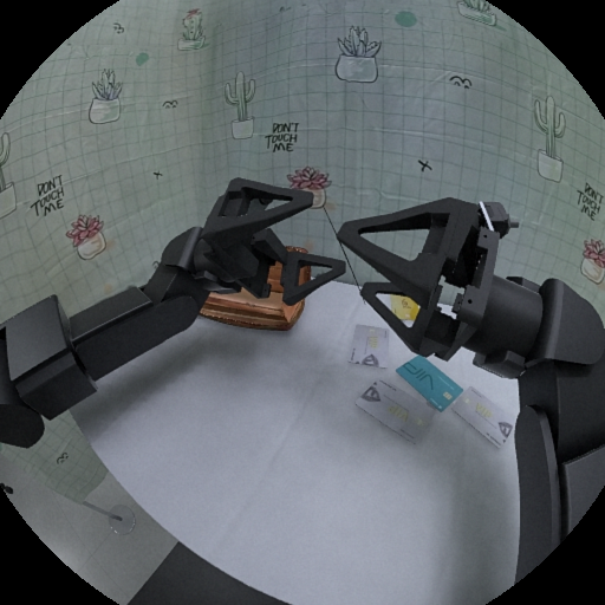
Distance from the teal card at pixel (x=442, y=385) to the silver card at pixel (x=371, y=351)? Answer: 0.111 metres
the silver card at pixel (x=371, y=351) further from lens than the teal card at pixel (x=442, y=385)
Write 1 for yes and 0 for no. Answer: 1
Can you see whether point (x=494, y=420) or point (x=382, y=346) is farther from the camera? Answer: point (x=382, y=346)
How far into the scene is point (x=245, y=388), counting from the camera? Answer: 0.283 metres
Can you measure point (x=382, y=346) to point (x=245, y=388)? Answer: 0.198 metres
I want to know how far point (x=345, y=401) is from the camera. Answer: 0.264 metres
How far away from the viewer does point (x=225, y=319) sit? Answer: 0.391 metres
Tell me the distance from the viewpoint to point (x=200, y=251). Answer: 0.242 metres
